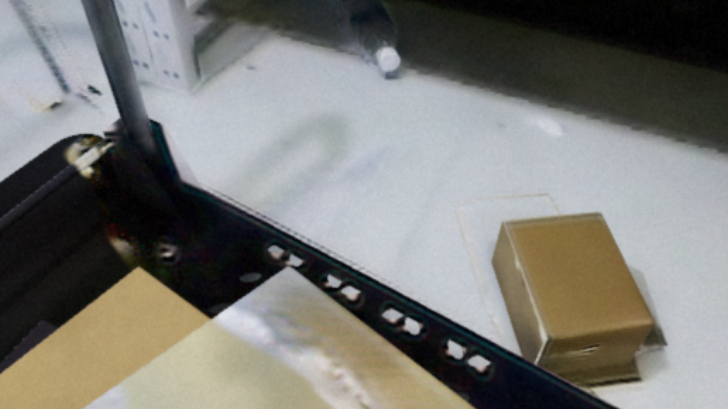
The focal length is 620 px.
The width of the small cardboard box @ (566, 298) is fourteen centimetres.
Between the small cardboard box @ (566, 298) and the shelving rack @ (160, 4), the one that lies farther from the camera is the shelving rack.
